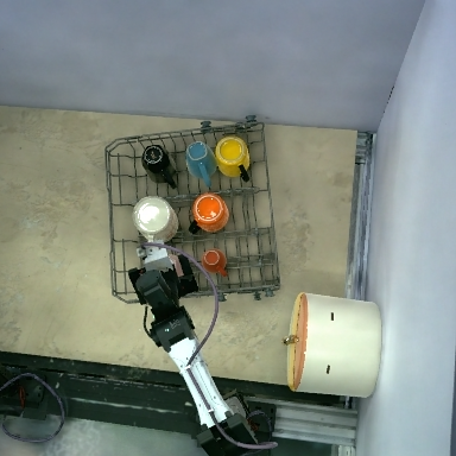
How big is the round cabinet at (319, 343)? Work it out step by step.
Actual span ≈ 23.8 cm
Opposite edges: (281, 340), (381, 349)
Span in the image = √((381 − 281)² + (349 − 340)²) = 100 px
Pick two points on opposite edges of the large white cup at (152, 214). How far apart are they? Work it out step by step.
Actual span ≈ 13.7 cm
Opposite edges: (139, 200), (172, 237)
Span in the image = √((172 − 139)² + (237 − 200)²) = 50 px
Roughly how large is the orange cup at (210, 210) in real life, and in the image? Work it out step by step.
Actual span ≈ 10.3 cm
Opposite edges: (206, 230), (215, 194)
Span in the image = √((215 − 206)² + (230 − 194)²) = 37 px
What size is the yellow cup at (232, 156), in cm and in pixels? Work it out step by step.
Actual span ≈ 11.1 cm
Opposite edges: (231, 136), (233, 176)
Span in the image = √((233 − 231)² + (176 − 136)²) = 40 px
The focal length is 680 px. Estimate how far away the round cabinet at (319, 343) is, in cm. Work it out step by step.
Depth = focal length × actual span / span in the image = 680 × 23.8 / 100 = 161.8 cm
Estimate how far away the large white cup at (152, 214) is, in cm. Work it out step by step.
Depth = focal length × actual span / span in the image = 680 × 13.7 / 50 = 186.3 cm
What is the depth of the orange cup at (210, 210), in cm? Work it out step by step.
Depth = focal length × actual span / span in the image = 680 × 10.3 / 37 = 189.3 cm
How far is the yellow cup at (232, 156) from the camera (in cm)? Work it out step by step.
Depth = focal length × actual span / span in the image = 680 × 11.1 / 40 = 188.7 cm
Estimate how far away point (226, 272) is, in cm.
182.4
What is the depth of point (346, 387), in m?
1.54
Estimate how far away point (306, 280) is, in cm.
179.5
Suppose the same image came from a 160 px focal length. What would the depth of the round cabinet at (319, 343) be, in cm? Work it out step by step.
Depth = focal length × actual span / span in the image = 160 × 23.8 / 100 = 38.1 cm
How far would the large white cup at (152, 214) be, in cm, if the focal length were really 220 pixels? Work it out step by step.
Depth = focal length × actual span / span in the image = 220 × 13.7 / 50 = 60.3 cm
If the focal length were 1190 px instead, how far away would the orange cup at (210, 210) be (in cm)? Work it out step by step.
Depth = focal length × actual span / span in the image = 1190 × 10.3 / 37 = 331.3 cm
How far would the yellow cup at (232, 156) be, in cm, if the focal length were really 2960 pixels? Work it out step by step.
Depth = focal length × actual span / span in the image = 2960 × 11.1 / 40 = 821.4 cm
